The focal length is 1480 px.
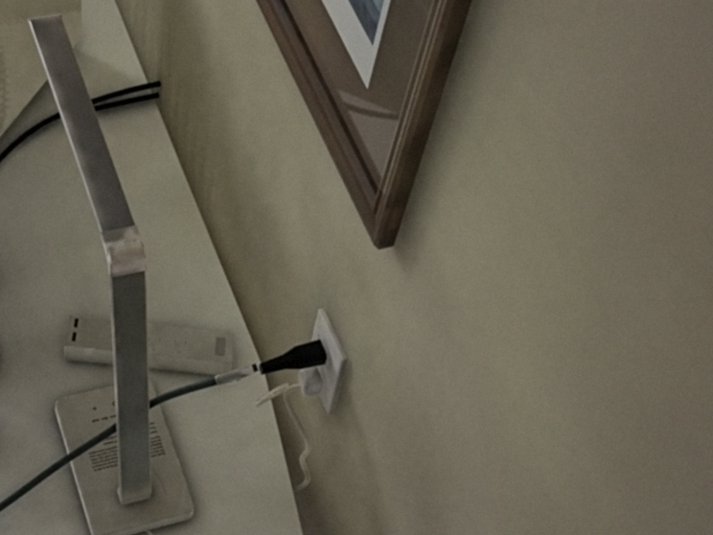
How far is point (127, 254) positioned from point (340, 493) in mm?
415

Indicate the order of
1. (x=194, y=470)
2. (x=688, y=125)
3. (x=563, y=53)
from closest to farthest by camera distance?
(x=688, y=125) → (x=563, y=53) → (x=194, y=470)

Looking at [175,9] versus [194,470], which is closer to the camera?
[194,470]

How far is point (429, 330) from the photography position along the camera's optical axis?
4.290ft

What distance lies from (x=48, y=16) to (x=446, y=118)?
575 mm

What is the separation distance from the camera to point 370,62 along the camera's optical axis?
128.5 centimetres

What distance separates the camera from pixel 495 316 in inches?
46.24

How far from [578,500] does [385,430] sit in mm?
386

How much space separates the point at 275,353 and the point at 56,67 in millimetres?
448

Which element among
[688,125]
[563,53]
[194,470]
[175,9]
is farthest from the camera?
[175,9]

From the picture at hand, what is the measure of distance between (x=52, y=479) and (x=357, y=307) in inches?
17.75

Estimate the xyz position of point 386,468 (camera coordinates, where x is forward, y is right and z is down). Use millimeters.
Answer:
(1493, 31, 203)

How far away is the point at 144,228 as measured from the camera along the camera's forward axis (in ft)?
6.227

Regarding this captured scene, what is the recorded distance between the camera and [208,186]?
1.886 m

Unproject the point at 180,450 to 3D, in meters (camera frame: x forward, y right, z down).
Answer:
(1.721, -0.205, 0.213)

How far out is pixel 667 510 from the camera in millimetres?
991

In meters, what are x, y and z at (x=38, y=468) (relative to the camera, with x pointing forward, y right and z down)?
(1.678, -0.362, 0.229)

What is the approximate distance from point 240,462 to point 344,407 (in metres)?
0.210

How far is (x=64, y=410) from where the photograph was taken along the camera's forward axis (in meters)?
1.703

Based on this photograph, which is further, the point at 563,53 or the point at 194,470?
the point at 194,470

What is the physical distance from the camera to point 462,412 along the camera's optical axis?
4.200 ft

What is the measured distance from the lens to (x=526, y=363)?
114.2cm
